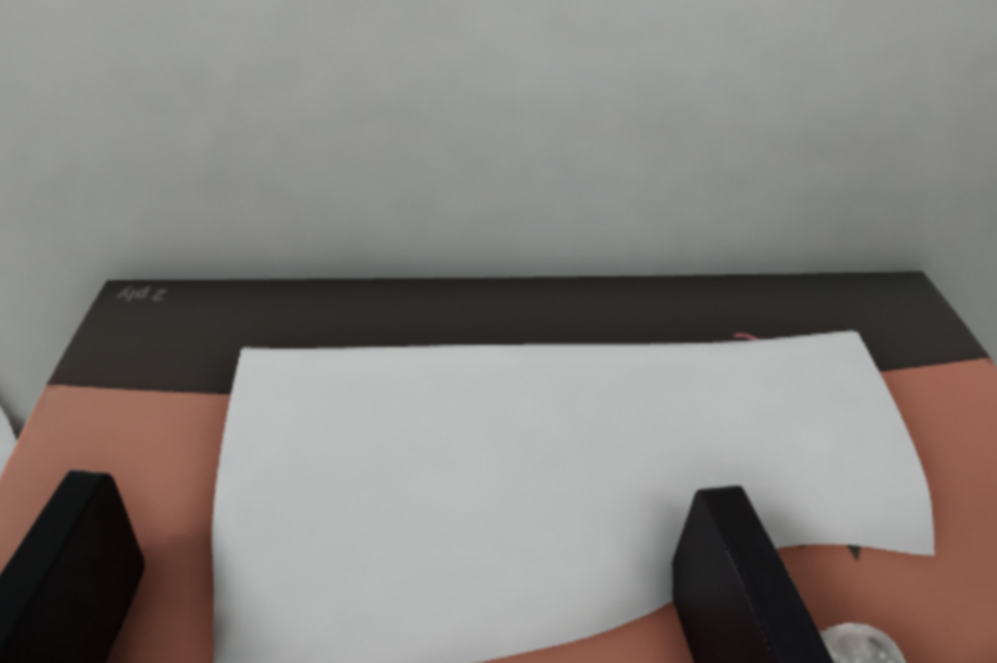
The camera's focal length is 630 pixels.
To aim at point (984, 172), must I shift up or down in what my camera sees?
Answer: The answer is up.
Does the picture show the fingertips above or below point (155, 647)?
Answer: In the picture, the fingertips are above point (155, 647).
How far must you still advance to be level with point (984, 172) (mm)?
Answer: Point (984, 172) is 55 millimetres ahead.
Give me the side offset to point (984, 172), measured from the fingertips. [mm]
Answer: It's 164 millimetres to the right.
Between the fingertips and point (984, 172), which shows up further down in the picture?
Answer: The fingertips are further down in the picture.
